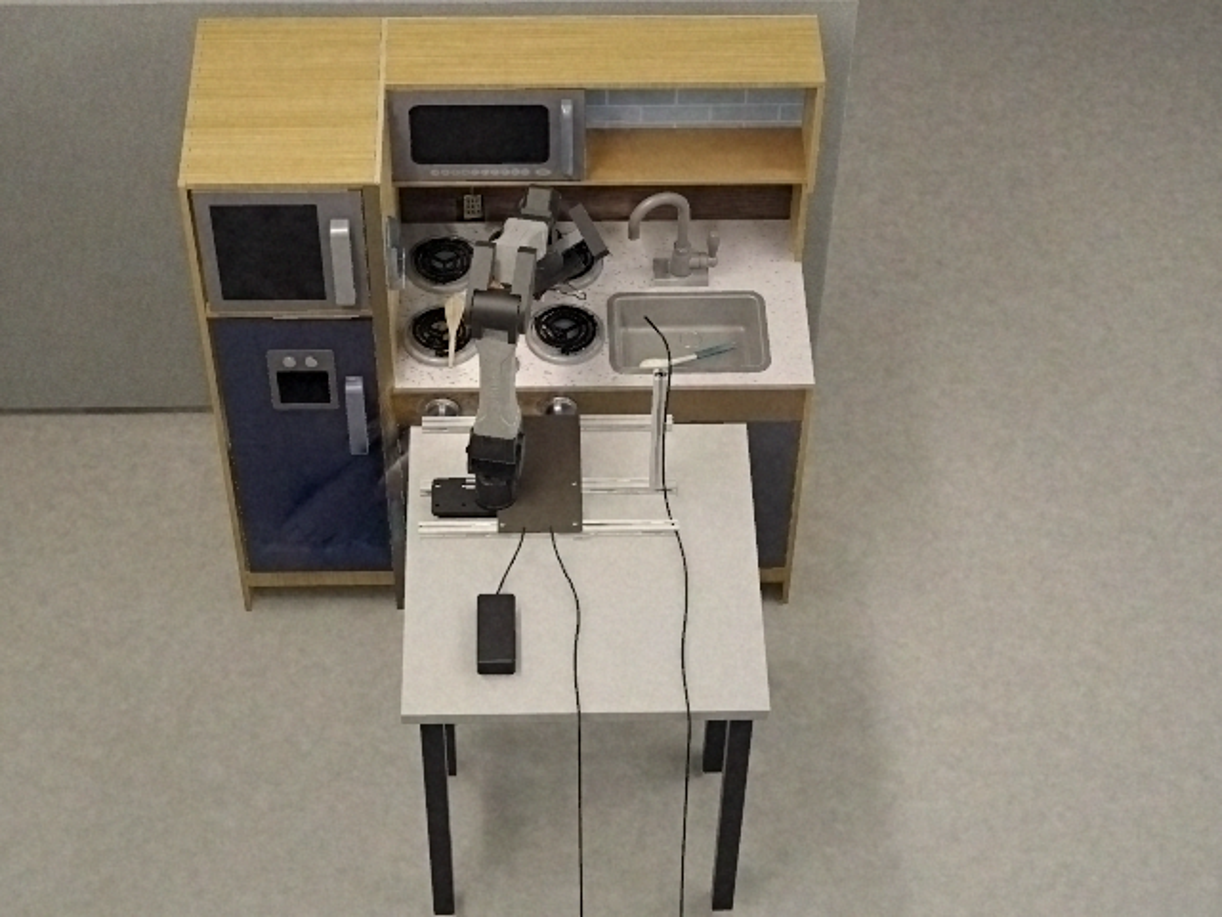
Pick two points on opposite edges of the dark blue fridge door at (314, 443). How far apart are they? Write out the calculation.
Physical size ≈ 25.7 cm
Opposite edges: (231, 450), (383, 438)
Apparent size = √((383 − 231)² + (450 − 438)²) = 152 px
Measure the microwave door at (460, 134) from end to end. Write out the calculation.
Physical size ≈ 30.8 cm
Opposite edges: (389, 136), (583, 133)
Apparent size = √((583 − 389)² + (136 − 133)²) = 194 px
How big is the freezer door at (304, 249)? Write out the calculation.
Physical size ≈ 25.0 cm
Opposite edges: (200, 251), (364, 249)
Apparent size = √((364 − 200)² + (251 − 249)²) = 164 px
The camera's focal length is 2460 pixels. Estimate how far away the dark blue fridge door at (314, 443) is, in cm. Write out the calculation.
Distance from the camera = focal length × physical size ÷ apparent size = 2460 × 25.7 ÷ 152 = 415.9 cm
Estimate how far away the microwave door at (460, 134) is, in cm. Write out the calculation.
Distance from the camera = focal length × physical size ÷ apparent size = 2460 × 30.8 ÷ 194 = 390.6 cm
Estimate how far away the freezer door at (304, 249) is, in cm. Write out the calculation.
Distance from the camera = focal length × physical size ÷ apparent size = 2460 × 25.0 ÷ 164 = 375.0 cm
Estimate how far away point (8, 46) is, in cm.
404.0
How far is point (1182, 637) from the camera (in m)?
4.46
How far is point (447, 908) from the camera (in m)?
4.05
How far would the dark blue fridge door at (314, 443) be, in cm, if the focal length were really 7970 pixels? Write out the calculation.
Distance from the camera = focal length × physical size ÷ apparent size = 7970 × 25.7 ÷ 152 = 1347.6 cm
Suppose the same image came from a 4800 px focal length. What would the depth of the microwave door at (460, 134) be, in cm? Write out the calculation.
Distance from the camera = focal length × physical size ÷ apparent size = 4800 × 30.8 ÷ 194 = 762.1 cm
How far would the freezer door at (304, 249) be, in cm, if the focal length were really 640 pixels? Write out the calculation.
Distance from the camera = focal length × physical size ÷ apparent size = 640 × 25.0 ÷ 164 = 97.6 cm
